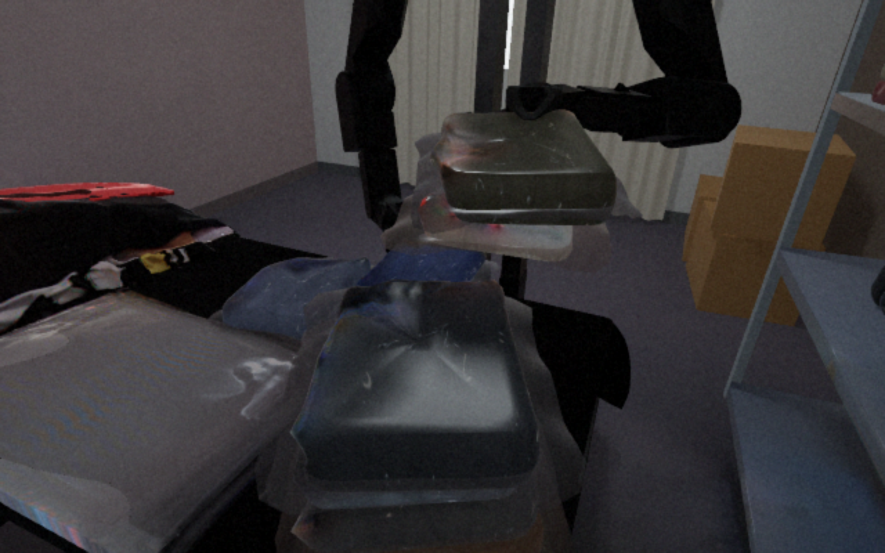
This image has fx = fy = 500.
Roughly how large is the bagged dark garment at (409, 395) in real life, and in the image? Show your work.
Real size ≈ 20.1 cm
Edge pixels: (283, 397), (555, 393)
Apparent size = √((555 - 283)² + (397 - 393)²) = 272 px
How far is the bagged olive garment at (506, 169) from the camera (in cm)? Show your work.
Real size ≈ 19.4 cm
Edge pixels: (416, 175), (609, 164)
Apparent size = √((609 - 416)² + (175 - 164)²) = 193 px
Depth = focal length · real size / apparent size = 500 · 19.4 / 193 = 50.3 cm
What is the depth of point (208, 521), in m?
0.439
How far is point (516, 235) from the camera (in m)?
0.440
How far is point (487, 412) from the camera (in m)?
0.308
